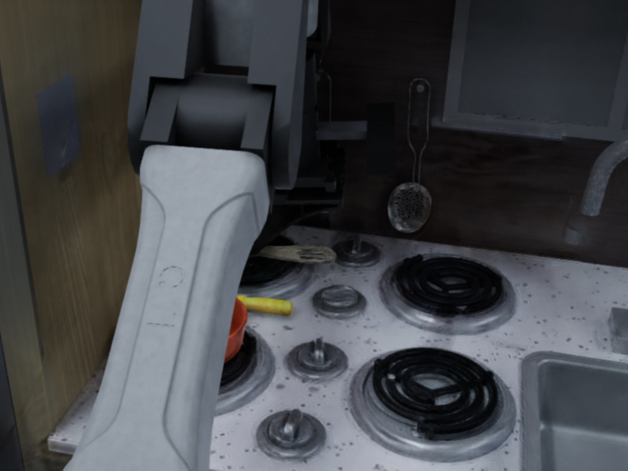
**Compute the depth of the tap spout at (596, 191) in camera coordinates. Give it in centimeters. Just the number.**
75.0

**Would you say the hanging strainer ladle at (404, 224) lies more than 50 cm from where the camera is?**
yes

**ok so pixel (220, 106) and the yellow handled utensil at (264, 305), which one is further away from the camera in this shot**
yellow handled utensil at (264, 305)

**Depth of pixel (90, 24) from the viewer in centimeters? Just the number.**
62.4

